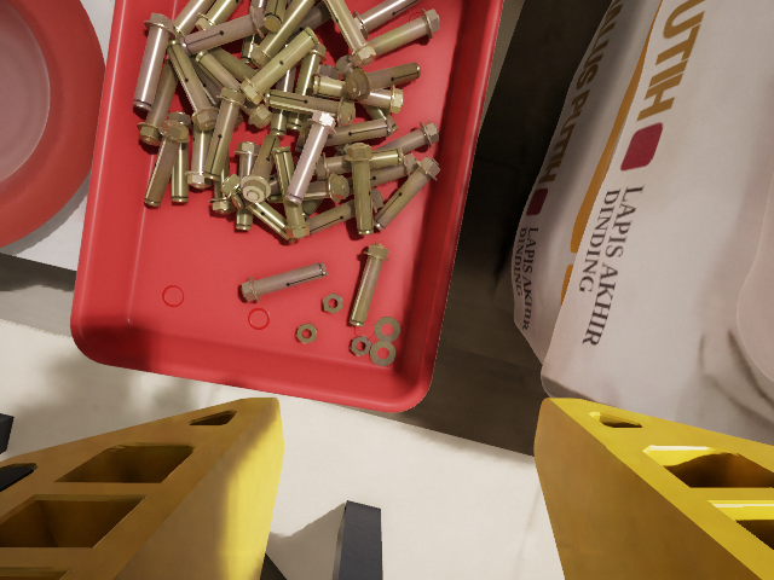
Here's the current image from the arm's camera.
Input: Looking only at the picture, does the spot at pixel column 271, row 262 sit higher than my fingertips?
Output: Yep.
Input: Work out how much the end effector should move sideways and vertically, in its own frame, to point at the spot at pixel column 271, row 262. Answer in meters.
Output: The sideways and vertical offset from the gripper's axis to the spot at pixel column 271, row 262 is 0.087 meters to the left and 0.078 meters down.
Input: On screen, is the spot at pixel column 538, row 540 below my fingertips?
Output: Yep.
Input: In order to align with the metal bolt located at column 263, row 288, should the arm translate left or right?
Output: Left, that's it.
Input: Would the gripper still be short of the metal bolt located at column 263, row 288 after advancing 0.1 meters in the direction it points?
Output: Yep.
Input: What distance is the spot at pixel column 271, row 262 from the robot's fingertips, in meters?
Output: My estimate: 0.274 meters.
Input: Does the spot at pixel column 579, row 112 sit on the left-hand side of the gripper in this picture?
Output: Nope.
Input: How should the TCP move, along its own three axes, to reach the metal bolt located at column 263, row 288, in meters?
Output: It's 0.089 meters to the left, 0.088 meters down and 0.228 meters forward.
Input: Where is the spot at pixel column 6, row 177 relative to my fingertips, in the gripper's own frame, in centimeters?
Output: Using the gripper's own axes, the move from the fingertips to the spot at pixel column 6, row 177 is 25.7 centimeters to the left, 1.7 centimeters down and 25.1 centimeters forward.
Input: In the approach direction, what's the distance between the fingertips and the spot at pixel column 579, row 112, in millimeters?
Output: The spot at pixel column 579, row 112: 326 millimeters.
